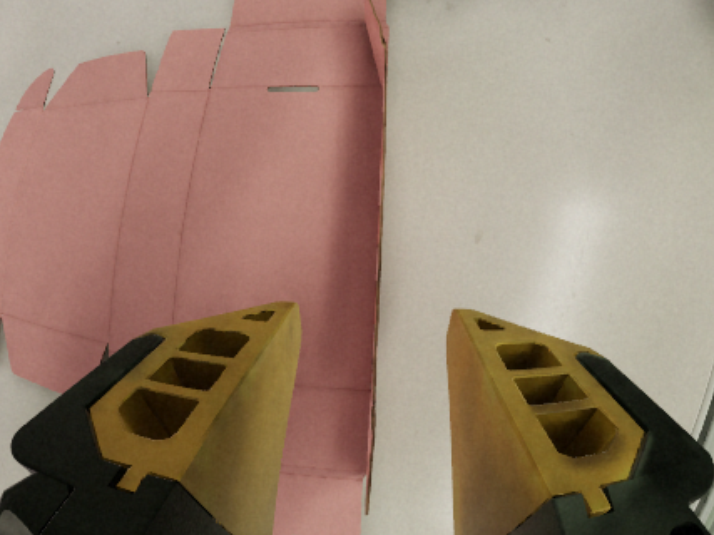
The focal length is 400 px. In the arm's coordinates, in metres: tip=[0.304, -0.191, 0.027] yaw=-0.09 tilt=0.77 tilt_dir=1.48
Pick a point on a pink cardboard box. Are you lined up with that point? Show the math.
Pink cardboard box: at (168, 211)
Going straight down, the gripper lands at: (374, 314)
Error right in the image ≈ -0.107 m
Error up in the image ≈ 0.043 m
Image right, in the arm's axes = (cos(yaw), sin(yaw)) = (cos(-0.09), sin(-0.09)) = (0.996, -0.090)
Image up, in the arm's axes = (-sin(yaw), cos(yaw)) = (0.090, 0.996)
Move = error right × image right + error up × image up = -0.107 × (0.996, -0.090) + 0.043 × (0.090, 0.996) = (-0.103, 0.052) m
Target = tip + move = (0.304, -0.191) + (-0.103, 0.052) = (0.201, -0.139) m
Length of the move = √((-0.103)² + 0.052²) = 0.115 m
Lined up (within 0.02 m)? 0.115 ≥ 0.02, so no
